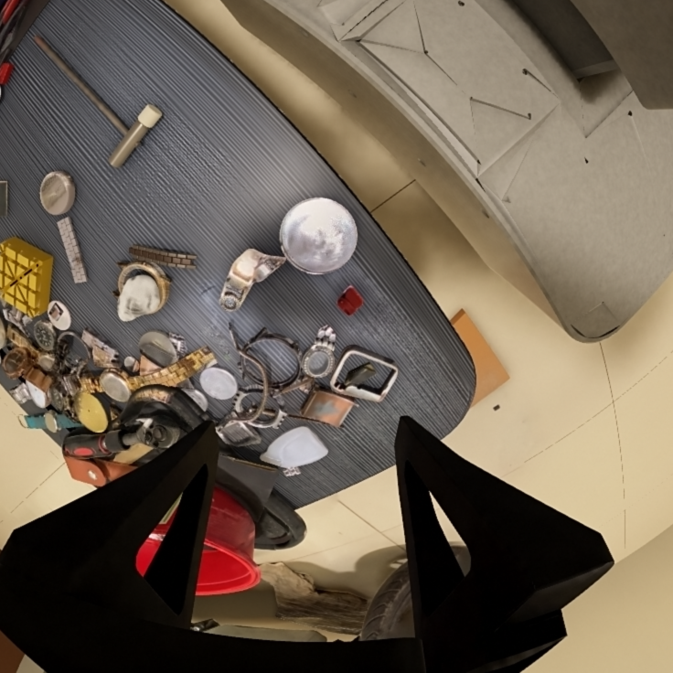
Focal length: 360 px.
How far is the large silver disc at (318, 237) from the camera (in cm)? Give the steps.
Physical size ≈ 4.5 cm
Opposite edges: (318, 197), (318, 274)
Size in the image = 274 - 197 = 77 px
Distance = focal length * physical size / size in the image = 360 * 4.5 / 77 = 21.0 cm
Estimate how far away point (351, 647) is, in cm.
3.2
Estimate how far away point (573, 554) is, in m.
0.036
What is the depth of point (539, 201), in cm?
19.6
